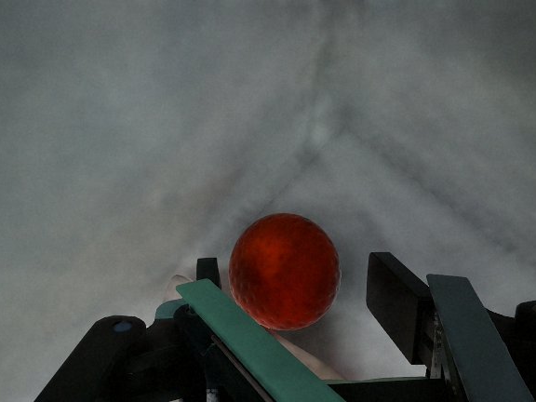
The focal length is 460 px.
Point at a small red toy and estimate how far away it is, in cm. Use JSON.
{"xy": [286, 247], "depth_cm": 16.4}
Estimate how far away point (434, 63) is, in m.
0.142
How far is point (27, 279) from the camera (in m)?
0.144
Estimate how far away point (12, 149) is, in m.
0.108
